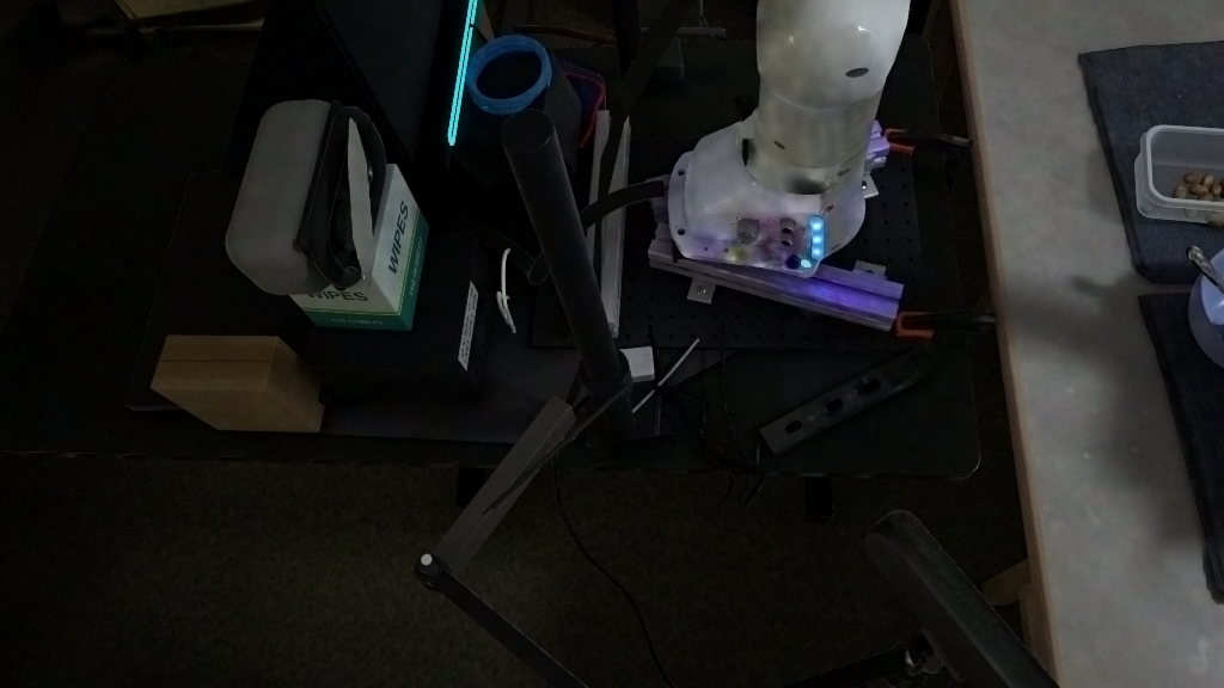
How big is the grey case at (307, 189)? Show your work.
True size: about 18.5 cm
Edge pixels: (294, 294), (320, 100)
Size in pixels = sqrt((320 - 294)^2 + (294 - 100)^2) = 196 px
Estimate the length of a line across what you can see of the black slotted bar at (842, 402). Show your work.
True size: about 20.0 cm
Edge pixels: (766, 442), (926, 359)
Size in pixels = sqrt((926 - 766)^2 + (442 - 359)^2) = 180 px
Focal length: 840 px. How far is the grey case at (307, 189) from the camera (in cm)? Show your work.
Distance from the camera = focal length * true size / size in pixels = 840 * 18.5 / 196 = 79.3 cm
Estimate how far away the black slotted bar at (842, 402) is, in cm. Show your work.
Distance from the camera = focal length * true size / size in pixels = 840 * 20.0 / 180 = 93.3 cm
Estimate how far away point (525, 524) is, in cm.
165.3
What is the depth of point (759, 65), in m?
0.617
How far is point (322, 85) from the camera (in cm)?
101.6
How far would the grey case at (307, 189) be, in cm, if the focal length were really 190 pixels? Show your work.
Distance from the camera = focal length * true size / size in pixels = 190 * 18.5 / 196 = 17.9 cm
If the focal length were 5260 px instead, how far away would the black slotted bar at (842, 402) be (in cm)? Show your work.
Distance from the camera = focal length * true size / size in pixels = 5260 * 20.0 / 180 = 584.4 cm
